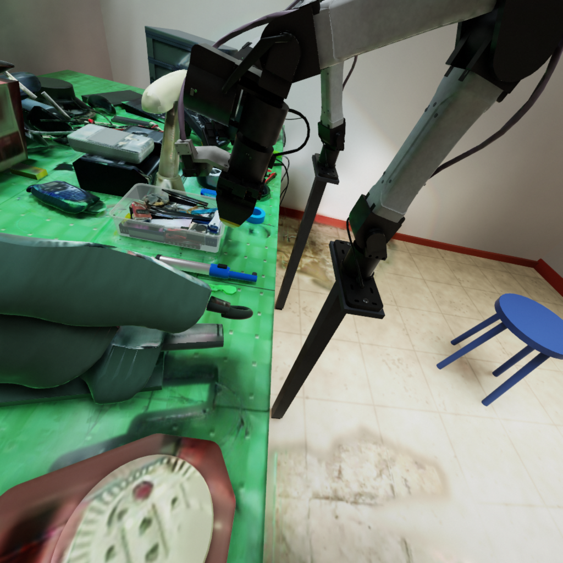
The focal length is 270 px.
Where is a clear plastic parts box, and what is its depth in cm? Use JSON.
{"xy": [165, 233], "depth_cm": 49.8}
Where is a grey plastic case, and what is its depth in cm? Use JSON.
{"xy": [125, 150], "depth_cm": 54.8}
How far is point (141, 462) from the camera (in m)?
0.24
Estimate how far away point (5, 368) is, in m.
0.25
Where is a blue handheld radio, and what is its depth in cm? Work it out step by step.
Location: (64, 190)
Edges: (34, 184), (101, 211)
Apparent size = sqrt((101 - 34)^2 + (211 - 184)^2) = 72 px
Real size: about 13.5 cm
Distance = focal length * real size / apparent size = 270 * 13.5 / 72 = 50.6 cm
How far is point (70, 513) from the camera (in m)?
0.21
